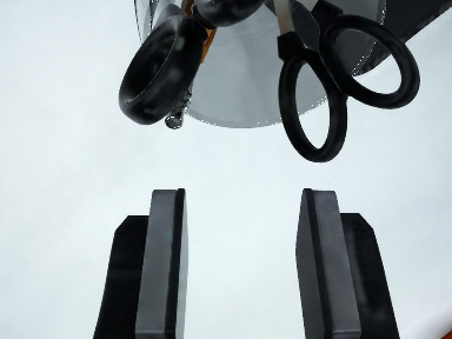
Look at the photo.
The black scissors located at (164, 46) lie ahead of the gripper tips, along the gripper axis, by 2.8 inches.
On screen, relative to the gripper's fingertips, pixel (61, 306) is lower.
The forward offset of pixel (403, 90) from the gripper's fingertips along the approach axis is 2.7 inches.
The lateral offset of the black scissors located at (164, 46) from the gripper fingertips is 0.9 inches to the left.
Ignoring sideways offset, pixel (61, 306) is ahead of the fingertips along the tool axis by 7.6 inches.
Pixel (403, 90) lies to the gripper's right.
